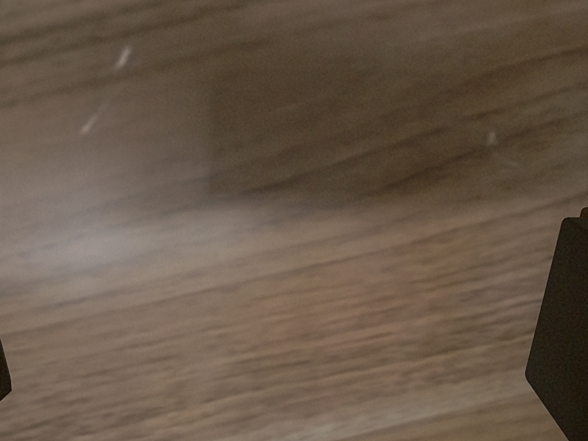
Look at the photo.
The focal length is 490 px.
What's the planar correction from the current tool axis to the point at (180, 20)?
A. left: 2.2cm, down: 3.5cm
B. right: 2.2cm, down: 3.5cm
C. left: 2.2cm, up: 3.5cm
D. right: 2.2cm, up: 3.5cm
C
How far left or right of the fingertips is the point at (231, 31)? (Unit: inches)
left: 0.4in
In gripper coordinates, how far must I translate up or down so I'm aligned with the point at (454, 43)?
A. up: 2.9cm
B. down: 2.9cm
A
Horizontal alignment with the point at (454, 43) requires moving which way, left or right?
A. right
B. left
A
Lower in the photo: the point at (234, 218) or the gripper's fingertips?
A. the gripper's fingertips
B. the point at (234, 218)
A
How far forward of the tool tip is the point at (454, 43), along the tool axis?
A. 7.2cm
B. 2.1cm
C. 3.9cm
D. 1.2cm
A
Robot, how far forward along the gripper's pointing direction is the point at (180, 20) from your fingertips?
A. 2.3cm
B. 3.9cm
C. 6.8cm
C
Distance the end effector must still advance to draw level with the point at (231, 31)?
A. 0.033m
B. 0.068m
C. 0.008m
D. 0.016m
B
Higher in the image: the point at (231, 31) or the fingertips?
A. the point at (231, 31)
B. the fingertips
A
